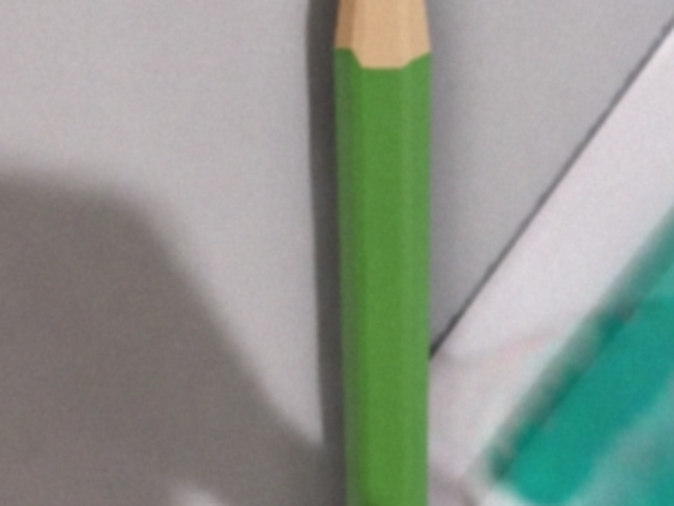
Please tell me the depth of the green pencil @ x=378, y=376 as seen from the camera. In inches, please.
Approximately 4.2in

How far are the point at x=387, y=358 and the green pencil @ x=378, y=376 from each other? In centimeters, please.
Approximately 0.2cm

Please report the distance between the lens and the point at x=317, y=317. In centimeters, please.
Approximately 11.3cm

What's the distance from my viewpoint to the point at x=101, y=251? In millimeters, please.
Approximately 112mm

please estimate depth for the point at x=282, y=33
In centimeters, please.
Approximately 10.4cm

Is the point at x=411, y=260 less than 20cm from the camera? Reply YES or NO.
YES

